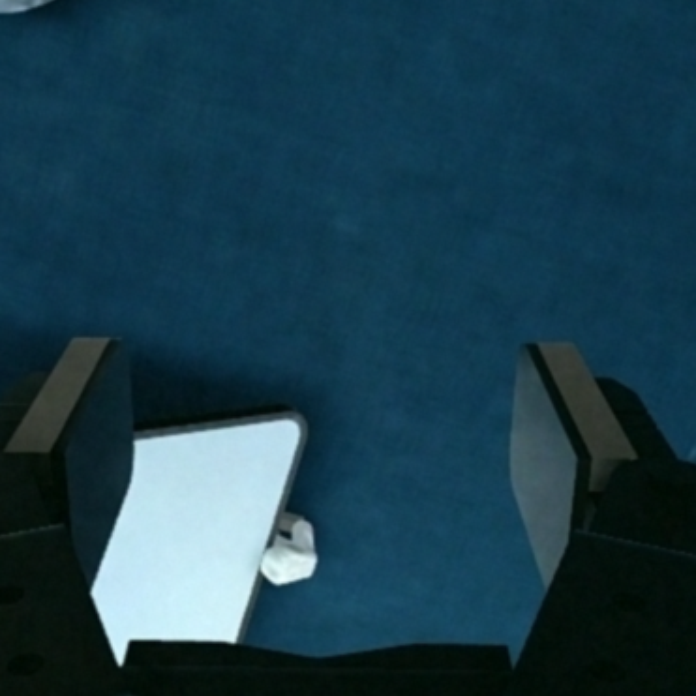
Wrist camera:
Please give distance of point column 408, row 526 from the easel located at column 280, row 567. A rough figure will do. The distance is about 7 cm.
depth from camera for the easel located at column 280, row 567
A rough figure will do. That's 41 cm.
How far off is point column 297, row 516 from whoever took this picture? A rough figure will do. It's 45 cm away.
Given point column 524, row 419 and point column 573, row 121, return the one closer to the camera. Point column 524, row 419 is nearer the lens.
Camera distance of point column 329, row 276? A rough figure will do. Looks like 41 cm.
Point column 329, row 276 and point column 644, row 535: distance? A rough figure will do. Straight line: 31 cm.
Tell me how far into the scene point column 408, row 526 sits, measured from the camera. A rough figure will do. Its depth is about 45 cm.
